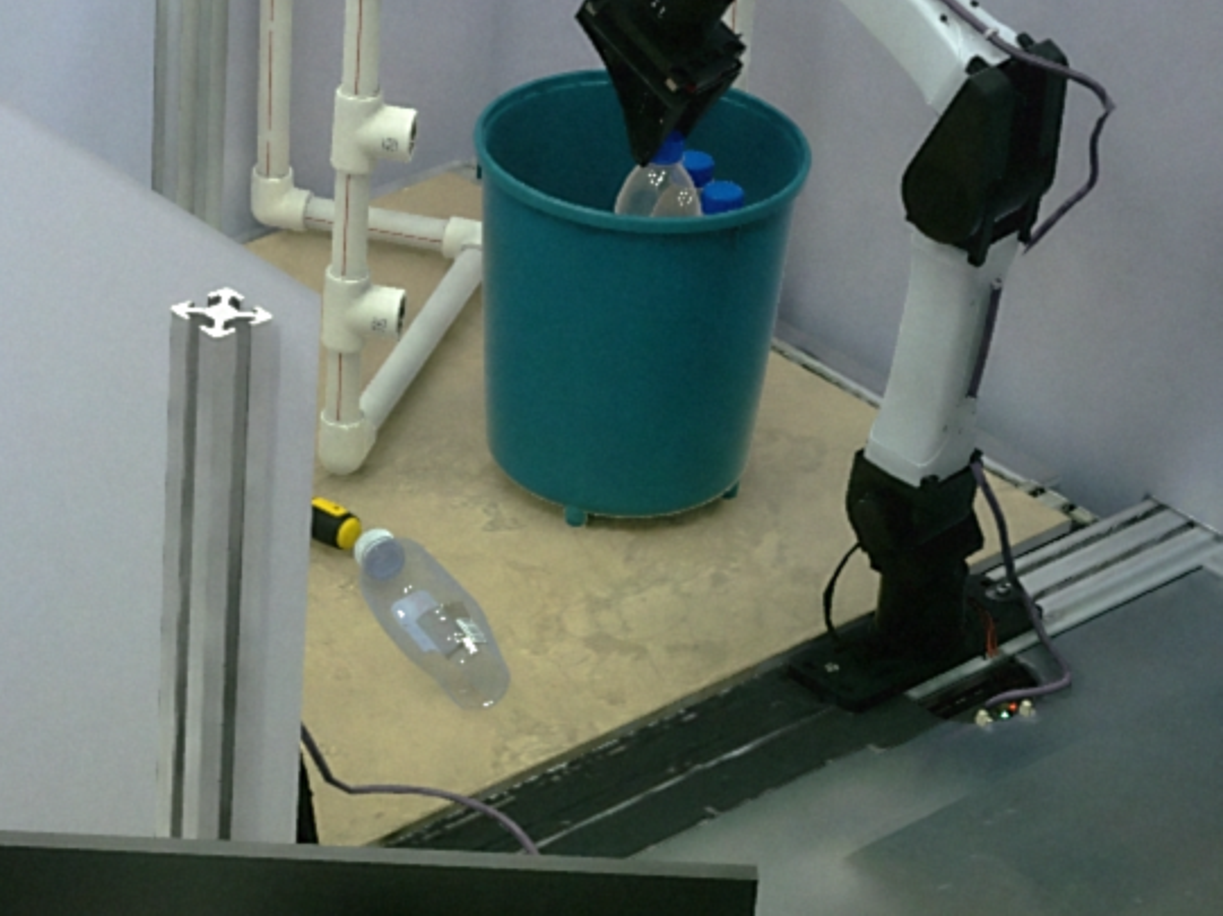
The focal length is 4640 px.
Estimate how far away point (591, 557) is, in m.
3.396
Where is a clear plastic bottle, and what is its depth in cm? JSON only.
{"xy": [457, 652], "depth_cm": 319.9}
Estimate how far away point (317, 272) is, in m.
3.764
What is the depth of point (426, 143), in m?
3.954
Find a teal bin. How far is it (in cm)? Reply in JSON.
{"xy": [625, 326], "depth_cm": 332.6}
